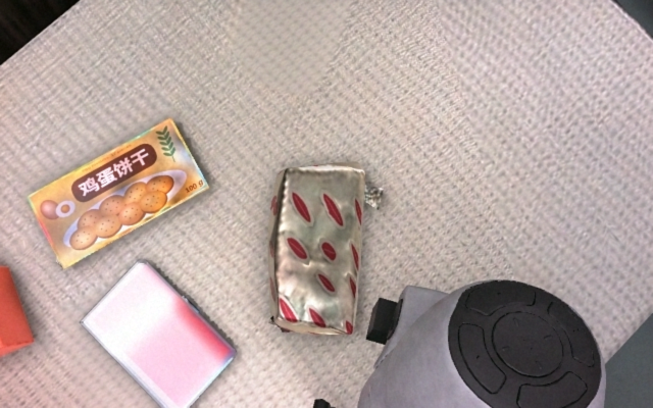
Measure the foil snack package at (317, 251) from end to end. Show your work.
Real size ~ 15.6 cm
Endpoints: (304, 333), (332, 163)
Apparent size = sqrt((332 - 304)**2 + (333 - 163)**2) = 172 px
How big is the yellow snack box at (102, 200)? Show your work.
Real size ~ 14.9 cm
Endpoints: (45, 232), (190, 153)
Apparent size = sqrt((190 - 45)**2 + (232 - 153)**2) = 165 px
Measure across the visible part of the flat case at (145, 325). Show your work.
Real size ~ 12.5 cm
Endpoints: (110, 289), (207, 387)
Apparent size = sqrt((207 - 110)**2 + (387 - 289)**2) = 138 px
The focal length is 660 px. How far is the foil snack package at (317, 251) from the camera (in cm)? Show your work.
Depth = focal length * real size / apparent size = 660 * 15.6 / 172 = 59.9 cm
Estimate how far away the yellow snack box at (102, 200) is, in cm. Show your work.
Depth = focal length * real size / apparent size = 660 * 14.9 / 165 = 59.6 cm
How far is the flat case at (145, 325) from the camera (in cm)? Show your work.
Depth = focal length * real size / apparent size = 660 * 12.5 / 138 = 59.8 cm
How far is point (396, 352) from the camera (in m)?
0.353
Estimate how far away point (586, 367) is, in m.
0.286
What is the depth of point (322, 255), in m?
0.587
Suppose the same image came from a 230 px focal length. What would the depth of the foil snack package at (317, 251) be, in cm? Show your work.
Depth = focal length * real size / apparent size = 230 * 15.6 / 172 = 20.9 cm
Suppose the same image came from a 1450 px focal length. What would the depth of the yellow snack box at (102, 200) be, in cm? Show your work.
Depth = focal length * real size / apparent size = 1450 * 14.9 / 165 = 130.9 cm
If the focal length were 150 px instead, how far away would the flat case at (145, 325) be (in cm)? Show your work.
Depth = focal length * real size / apparent size = 150 * 12.5 / 138 = 13.6 cm
